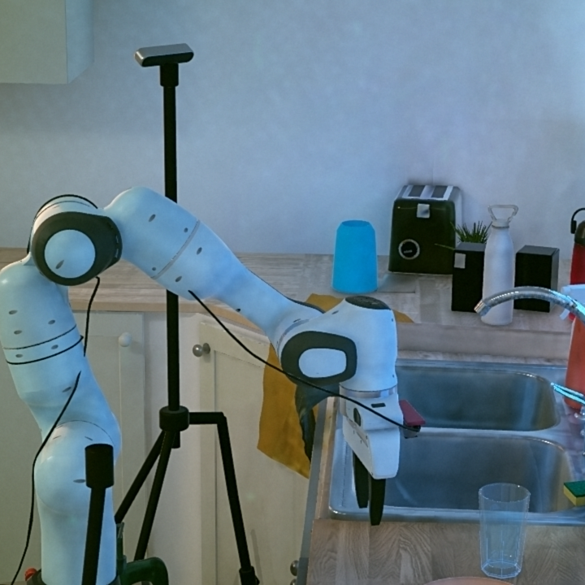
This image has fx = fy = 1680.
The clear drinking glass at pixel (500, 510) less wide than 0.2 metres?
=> Yes
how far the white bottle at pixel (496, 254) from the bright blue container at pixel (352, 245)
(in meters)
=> 0.43 metres
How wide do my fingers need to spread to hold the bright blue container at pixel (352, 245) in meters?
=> 0.11 metres
